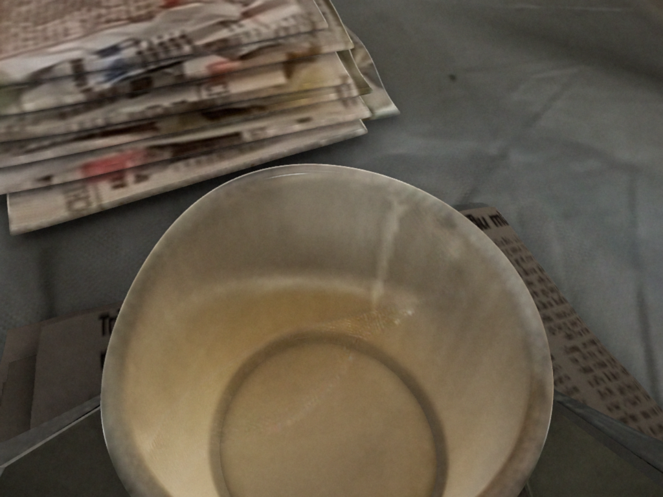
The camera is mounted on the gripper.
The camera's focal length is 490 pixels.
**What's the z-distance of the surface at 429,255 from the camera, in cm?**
About 10.7 cm.

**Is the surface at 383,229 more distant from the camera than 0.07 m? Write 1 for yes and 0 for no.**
1

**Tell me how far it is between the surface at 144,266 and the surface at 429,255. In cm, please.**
5.9 cm

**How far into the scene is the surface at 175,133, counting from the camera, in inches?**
It's roughly 7.9 in from the lens.

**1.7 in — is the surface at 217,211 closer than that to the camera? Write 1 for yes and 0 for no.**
0

